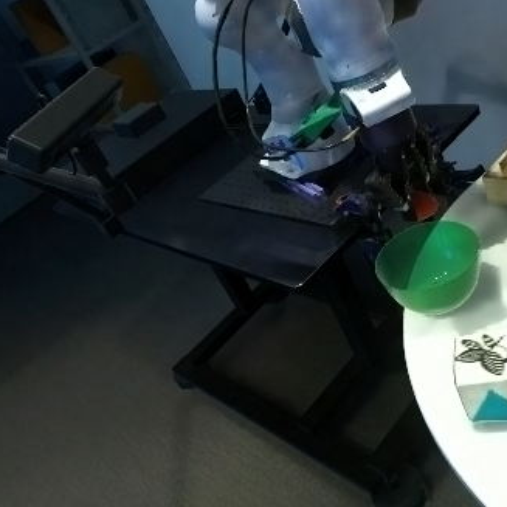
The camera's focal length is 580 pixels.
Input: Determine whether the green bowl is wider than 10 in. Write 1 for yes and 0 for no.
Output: 0
